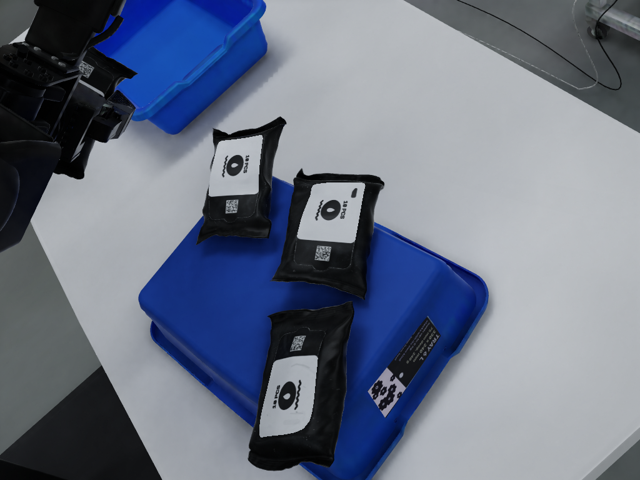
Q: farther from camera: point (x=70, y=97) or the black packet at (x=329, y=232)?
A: The black packet at (x=329, y=232)
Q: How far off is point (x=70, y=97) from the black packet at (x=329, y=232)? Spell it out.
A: Twenty-four centimetres
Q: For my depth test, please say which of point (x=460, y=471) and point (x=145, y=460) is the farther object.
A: Point (x=145, y=460)
